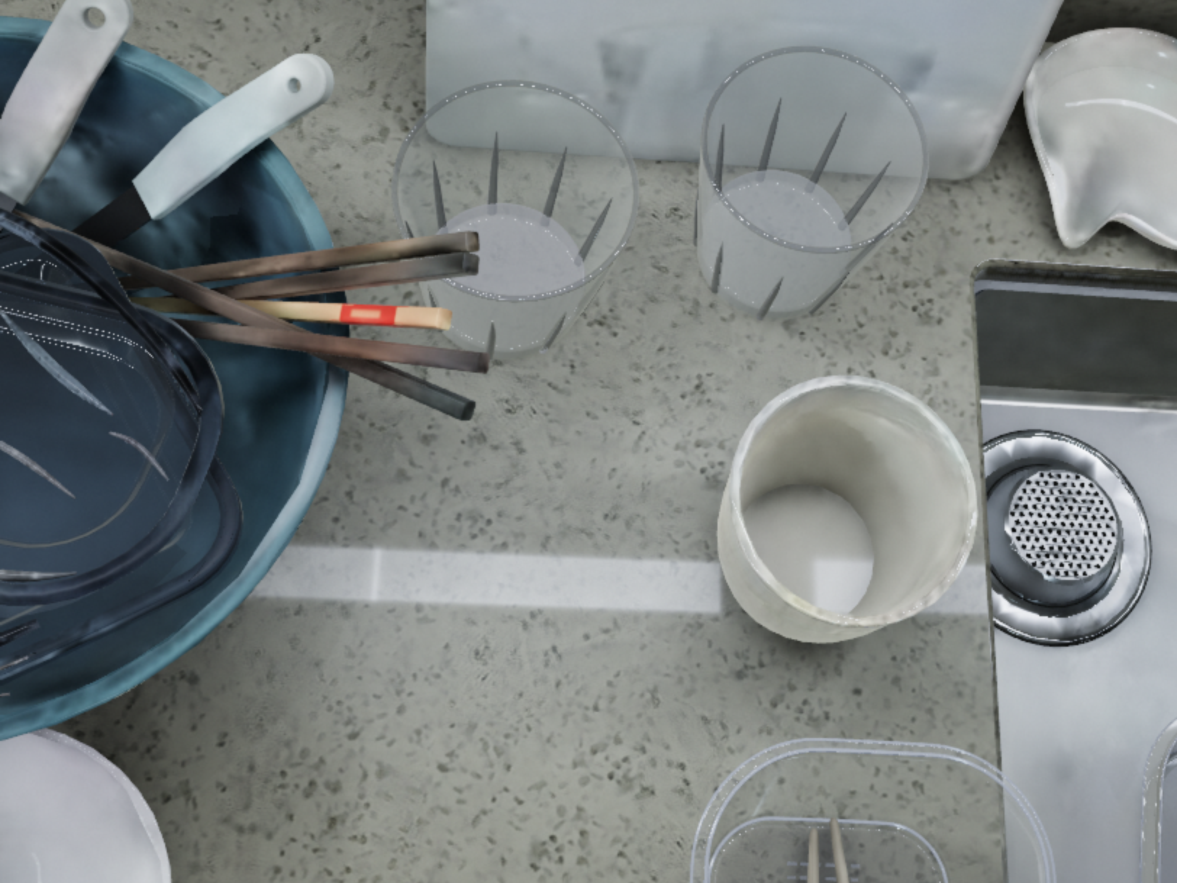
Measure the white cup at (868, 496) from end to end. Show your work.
Physical size ~ 9.8 cm
Opposite edges: (717, 547), (967, 464)
Size in the image = sqrt((967 - 717)**2 + (547 - 464)**2) = 263 px
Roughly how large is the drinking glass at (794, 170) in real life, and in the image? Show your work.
Physical size ~ 11.3 cm
Opposite edges: (700, 266), (889, 76)
Size in the image = sqrt((889 - 700)**2 + (266 - 76)**2) = 268 px
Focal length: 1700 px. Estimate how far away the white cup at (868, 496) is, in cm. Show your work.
Distance = focal length * physical size / size in the image = 1700 * 9.8 / 263 = 63.3 cm
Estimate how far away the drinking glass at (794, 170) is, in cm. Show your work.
Distance = focal length * physical size / size in the image = 1700 * 11.3 / 268 = 71.7 cm
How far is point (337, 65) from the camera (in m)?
0.745
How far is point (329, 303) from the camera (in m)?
0.578
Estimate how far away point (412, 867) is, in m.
0.627
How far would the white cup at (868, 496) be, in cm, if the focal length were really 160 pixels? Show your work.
Distance = focal length * physical size / size in the image = 160 * 9.8 / 263 = 6.0 cm
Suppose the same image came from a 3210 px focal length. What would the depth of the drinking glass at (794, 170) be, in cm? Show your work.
Distance = focal length * physical size / size in the image = 3210 * 11.3 / 268 = 135.3 cm
